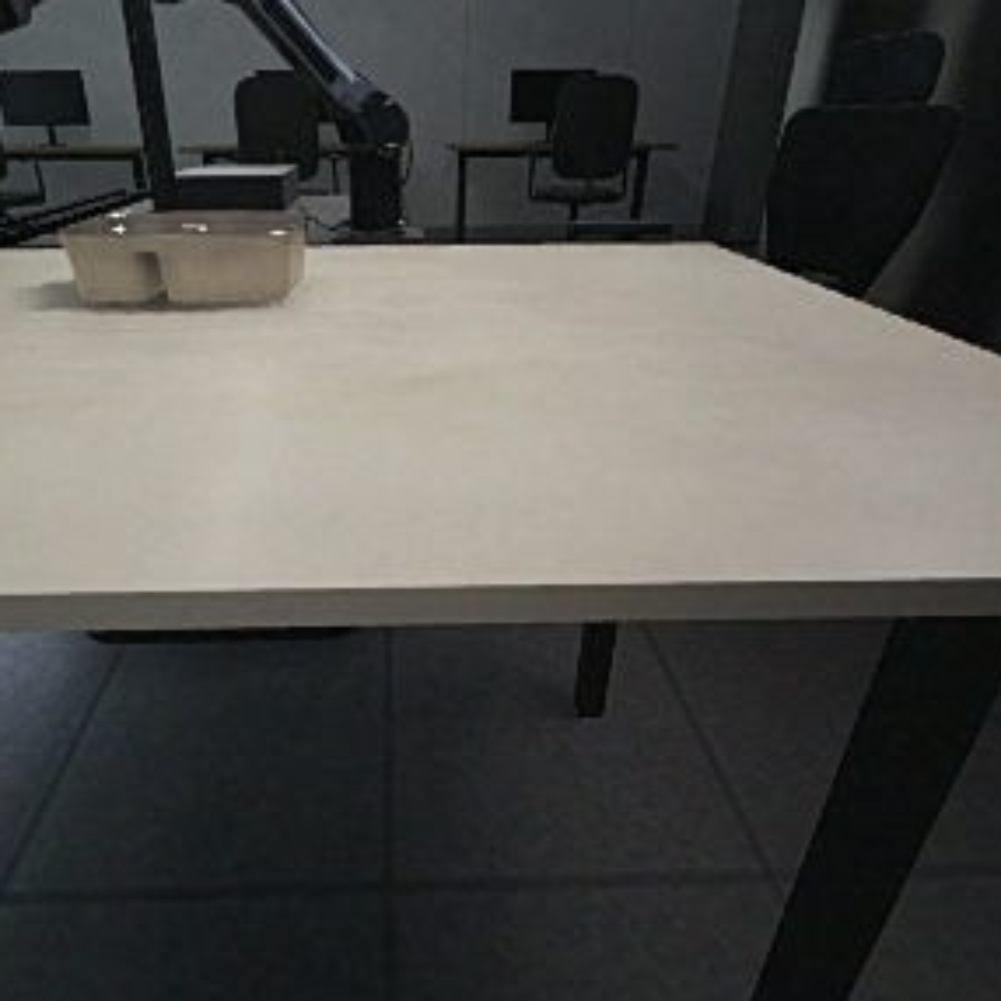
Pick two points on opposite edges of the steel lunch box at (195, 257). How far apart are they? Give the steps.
True size ~ 20.9 cm
Edges: (67, 257), (304, 257)
Size in the image = 304 - 67 = 237 px
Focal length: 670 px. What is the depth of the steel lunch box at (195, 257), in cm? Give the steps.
Distance = focal length * true size / size in the image = 670 * 20.9 / 237 = 59.1 cm
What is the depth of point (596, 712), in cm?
109.6
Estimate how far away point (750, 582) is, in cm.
24.7
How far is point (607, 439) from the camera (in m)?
0.356
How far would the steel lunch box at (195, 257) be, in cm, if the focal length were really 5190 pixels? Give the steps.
Distance = focal length * true size / size in the image = 5190 * 20.9 / 237 = 457.7 cm
